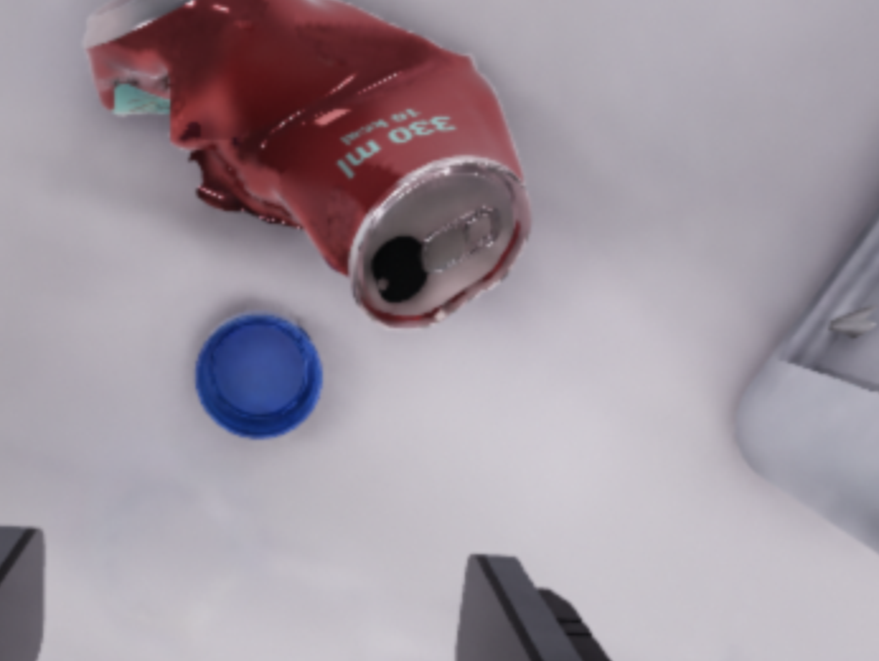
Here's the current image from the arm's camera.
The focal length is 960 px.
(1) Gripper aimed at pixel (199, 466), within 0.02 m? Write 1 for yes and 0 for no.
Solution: 0
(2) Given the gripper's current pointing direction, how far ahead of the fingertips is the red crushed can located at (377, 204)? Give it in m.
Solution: 0.11 m along the approach axis.
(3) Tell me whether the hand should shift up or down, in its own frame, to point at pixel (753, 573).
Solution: For pointing at pixel (753, 573), the required vertical shift in the gripper's own frame is down.
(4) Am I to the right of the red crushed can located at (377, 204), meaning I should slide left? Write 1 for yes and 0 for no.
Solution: 0
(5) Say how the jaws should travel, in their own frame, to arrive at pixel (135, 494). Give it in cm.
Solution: It's 4 cm left, 4 cm down and 16 cm forward in the gripper's frame.
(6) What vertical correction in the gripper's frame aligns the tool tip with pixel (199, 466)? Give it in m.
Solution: The up/down move of the end effector in its own frame that lines it up with pixel (199, 466) is 0.03 m down.
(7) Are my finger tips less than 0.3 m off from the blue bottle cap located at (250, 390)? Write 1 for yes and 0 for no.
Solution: 1
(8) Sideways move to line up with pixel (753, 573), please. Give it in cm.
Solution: Approximately 17 cm right.
